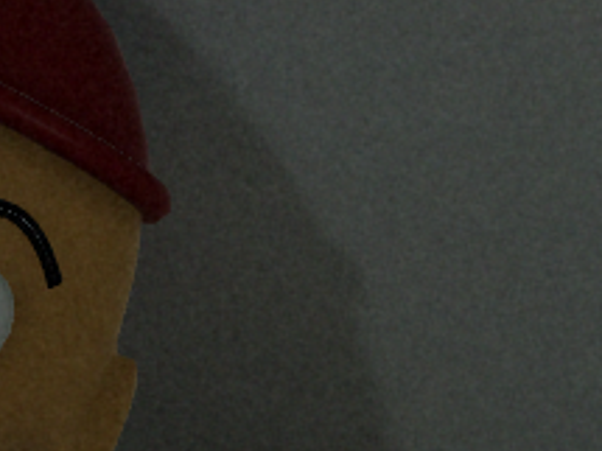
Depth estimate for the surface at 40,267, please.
~1.59 m
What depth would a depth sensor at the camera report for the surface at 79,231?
~1.60 m
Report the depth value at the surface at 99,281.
~1.61 m
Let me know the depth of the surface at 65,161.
~1.60 m
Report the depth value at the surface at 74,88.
~1.60 m
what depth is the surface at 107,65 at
~1.62 m
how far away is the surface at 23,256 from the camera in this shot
~1.59 m
